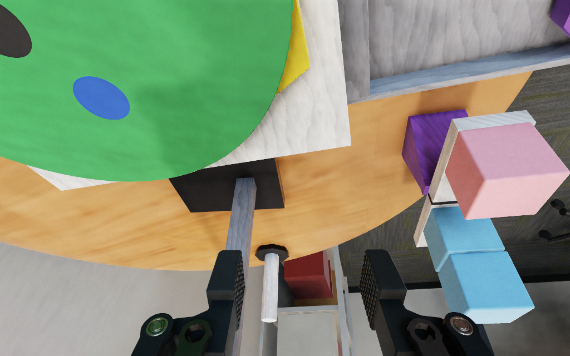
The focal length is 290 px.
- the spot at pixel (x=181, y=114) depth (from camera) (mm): 83
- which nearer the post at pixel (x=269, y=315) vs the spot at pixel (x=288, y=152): spot at pixel (x=288, y=152)
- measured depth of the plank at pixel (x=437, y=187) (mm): 165
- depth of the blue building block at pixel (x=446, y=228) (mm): 171
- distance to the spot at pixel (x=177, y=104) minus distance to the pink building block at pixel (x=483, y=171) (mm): -37
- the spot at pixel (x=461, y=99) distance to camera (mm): 189
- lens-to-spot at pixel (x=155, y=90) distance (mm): 77
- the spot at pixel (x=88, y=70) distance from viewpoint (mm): 73
